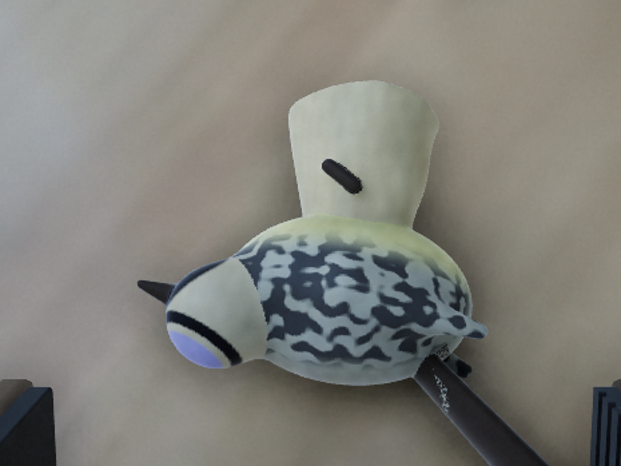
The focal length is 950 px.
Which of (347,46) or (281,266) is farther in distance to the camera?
(347,46)

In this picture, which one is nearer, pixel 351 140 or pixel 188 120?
pixel 351 140

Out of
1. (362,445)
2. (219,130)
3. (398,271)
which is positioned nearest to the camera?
(398,271)

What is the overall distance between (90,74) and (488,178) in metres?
0.079

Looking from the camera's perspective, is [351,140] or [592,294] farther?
[592,294]

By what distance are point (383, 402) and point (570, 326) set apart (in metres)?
0.037

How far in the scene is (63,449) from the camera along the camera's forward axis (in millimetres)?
159

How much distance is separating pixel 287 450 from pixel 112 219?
5.3cm

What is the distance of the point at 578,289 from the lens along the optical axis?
173mm

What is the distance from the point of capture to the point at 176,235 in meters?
0.174

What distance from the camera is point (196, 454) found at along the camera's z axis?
160 mm

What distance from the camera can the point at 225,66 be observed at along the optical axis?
0.615 ft

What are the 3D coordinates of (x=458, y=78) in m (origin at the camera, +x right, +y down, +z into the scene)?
(0.029, -0.031, 0.188)

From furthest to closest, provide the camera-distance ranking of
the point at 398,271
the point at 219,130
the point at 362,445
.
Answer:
the point at 219,130, the point at 362,445, the point at 398,271

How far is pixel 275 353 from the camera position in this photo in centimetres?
14.4

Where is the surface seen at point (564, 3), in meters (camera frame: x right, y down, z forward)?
(0.052, -0.047, 0.196)

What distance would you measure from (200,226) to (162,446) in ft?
0.132

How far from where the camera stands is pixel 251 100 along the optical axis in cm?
18.5

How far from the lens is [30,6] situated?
191mm

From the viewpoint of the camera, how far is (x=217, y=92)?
0.185 metres

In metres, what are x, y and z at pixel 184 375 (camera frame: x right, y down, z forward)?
(-0.022, 0.025, 0.165)

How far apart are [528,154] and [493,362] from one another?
0.138ft

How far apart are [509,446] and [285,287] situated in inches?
1.60
